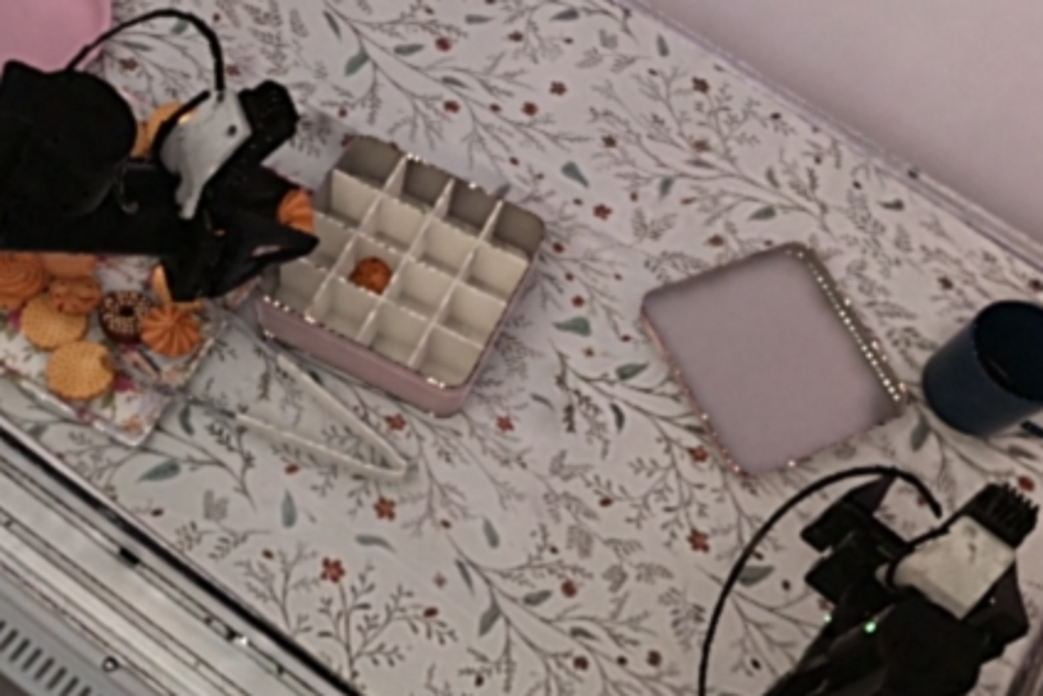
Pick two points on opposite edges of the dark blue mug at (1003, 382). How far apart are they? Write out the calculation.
Real span ≈ 11.1 cm
Edge pixels: (1003, 300), (1003, 432)
Apparent span = 432 − 300 = 132 px
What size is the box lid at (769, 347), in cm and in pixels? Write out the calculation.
Real span ≈ 18.9 cm
Edge pixels: (722, 265), (827, 449)
Apparent span = √((827 − 722)² + (449 − 265)²) = 212 px
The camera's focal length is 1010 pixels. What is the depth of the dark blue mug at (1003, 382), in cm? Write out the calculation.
Distance from the camera = focal length × real span ÷ apparent span = 1010 × 11.1 ÷ 132 = 84.9 cm
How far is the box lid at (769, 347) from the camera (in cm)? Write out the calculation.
Distance from the camera = focal length × real span ÷ apparent span = 1010 × 18.9 ÷ 212 = 90.0 cm
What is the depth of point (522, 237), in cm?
87.2
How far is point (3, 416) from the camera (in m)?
0.778
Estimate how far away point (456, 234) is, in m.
0.830
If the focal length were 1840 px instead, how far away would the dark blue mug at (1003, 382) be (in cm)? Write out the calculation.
Distance from the camera = focal length × real span ÷ apparent span = 1840 × 11.1 ÷ 132 = 154.7 cm
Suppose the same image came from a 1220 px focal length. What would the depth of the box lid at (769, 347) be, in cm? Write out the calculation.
Distance from the camera = focal length × real span ÷ apparent span = 1220 × 18.9 ÷ 212 = 108.8 cm
